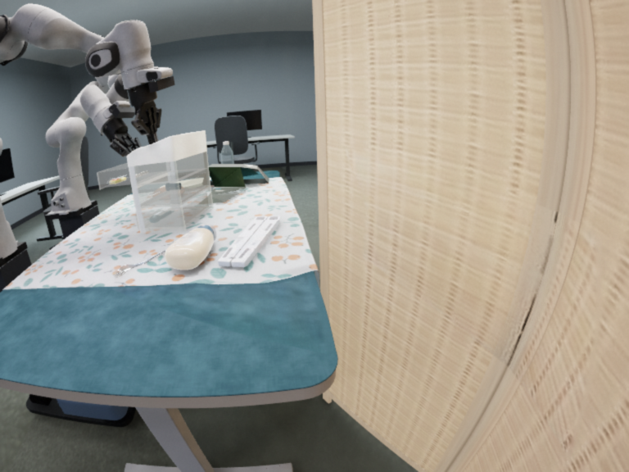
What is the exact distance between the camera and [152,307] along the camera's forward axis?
432mm

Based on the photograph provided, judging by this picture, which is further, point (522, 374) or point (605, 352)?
point (522, 374)

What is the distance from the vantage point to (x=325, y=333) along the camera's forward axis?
0.382m

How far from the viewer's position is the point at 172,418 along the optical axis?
0.550 metres

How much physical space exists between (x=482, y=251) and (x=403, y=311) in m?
0.244

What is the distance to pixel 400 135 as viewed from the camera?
20.62 inches

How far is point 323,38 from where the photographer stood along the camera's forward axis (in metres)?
0.599

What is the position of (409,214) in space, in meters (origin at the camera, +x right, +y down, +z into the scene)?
(0.178, -0.041, 0.557)

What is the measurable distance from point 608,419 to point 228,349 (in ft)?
1.582

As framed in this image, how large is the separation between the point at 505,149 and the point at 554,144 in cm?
7.8

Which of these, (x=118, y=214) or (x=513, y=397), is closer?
(x=513, y=397)

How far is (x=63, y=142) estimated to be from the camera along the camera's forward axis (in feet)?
2.906

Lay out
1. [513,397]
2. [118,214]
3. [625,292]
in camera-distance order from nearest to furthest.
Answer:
[625,292] < [513,397] < [118,214]

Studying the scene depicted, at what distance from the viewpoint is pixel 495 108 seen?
1.199ft

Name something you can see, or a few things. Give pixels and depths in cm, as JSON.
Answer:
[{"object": "cream bottle", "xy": [199, 247], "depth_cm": 55.1}, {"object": "dark green cardboard box", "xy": [227, 185], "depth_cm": 119.9}, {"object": "white flat rectangular bars", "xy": [248, 242], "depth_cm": 63.6}]

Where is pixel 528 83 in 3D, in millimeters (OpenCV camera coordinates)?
(294, -210, 310)

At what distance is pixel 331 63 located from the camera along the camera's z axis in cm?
60.7

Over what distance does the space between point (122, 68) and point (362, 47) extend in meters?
0.566
